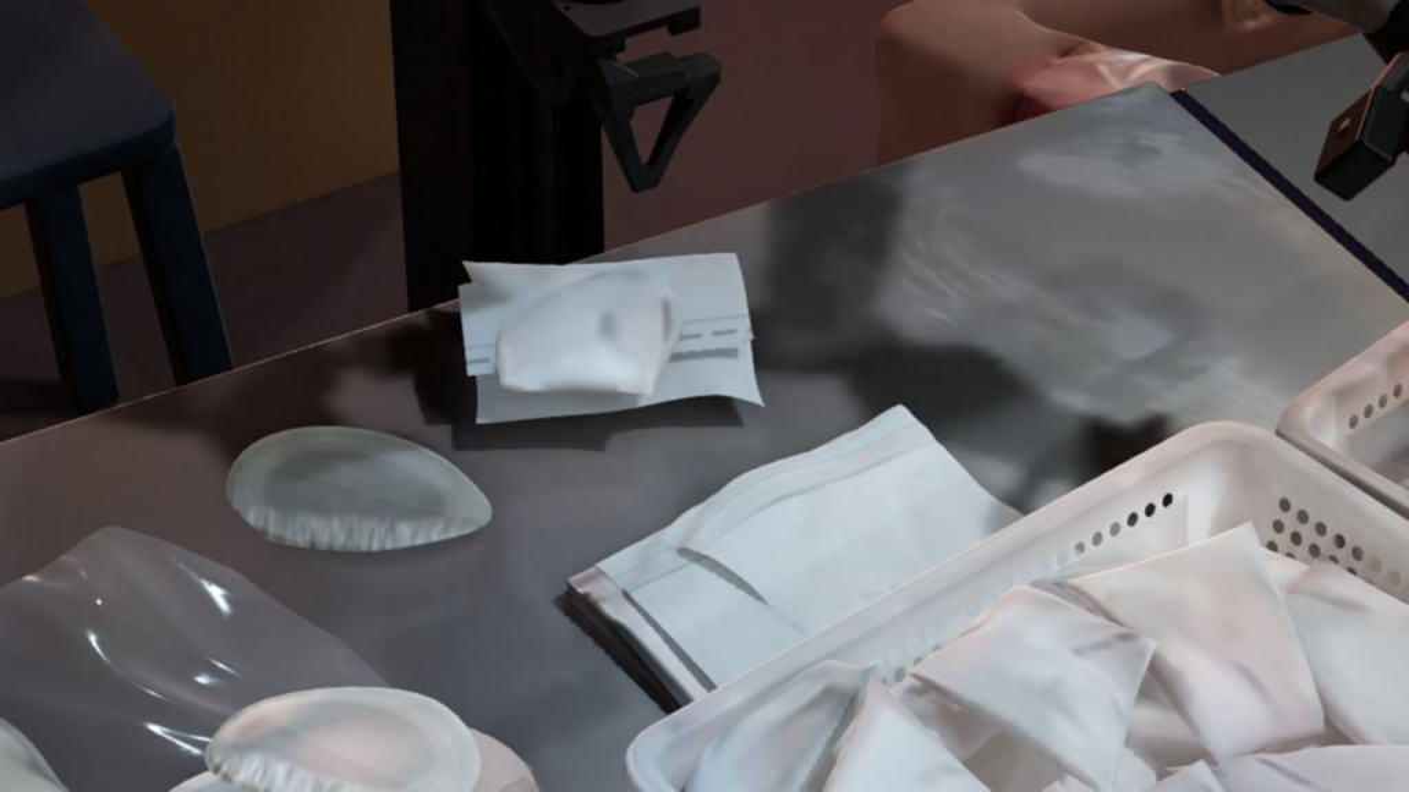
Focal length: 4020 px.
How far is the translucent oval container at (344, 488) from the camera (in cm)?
211.4
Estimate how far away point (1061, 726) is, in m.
1.78
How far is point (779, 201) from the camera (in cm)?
233.2
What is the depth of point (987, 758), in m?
1.85
